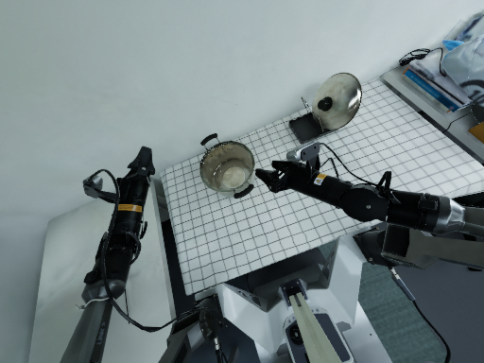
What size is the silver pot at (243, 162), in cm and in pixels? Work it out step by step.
Real span ≈ 24.8 cm
Opposite edges: (199, 164), (254, 167)
Span in the image = √((254 - 199)² + (167 - 164)²) = 55 px
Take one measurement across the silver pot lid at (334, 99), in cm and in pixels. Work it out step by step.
Real span ≈ 19.0 cm
Opposite edges: (318, 88), (356, 113)
Span in the image = √((356 - 318)² + (113 - 88)²) = 45 px
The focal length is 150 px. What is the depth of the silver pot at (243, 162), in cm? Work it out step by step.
Depth = focal length × real span / span in the image = 150 × 24.8 / 55 = 67.6 cm
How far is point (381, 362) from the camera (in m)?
0.48
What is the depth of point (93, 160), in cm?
60.1
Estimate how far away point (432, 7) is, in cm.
56.8
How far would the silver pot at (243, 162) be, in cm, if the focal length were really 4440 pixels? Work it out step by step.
Depth = focal length × real span / span in the image = 4440 × 24.8 / 55 = 2002.0 cm
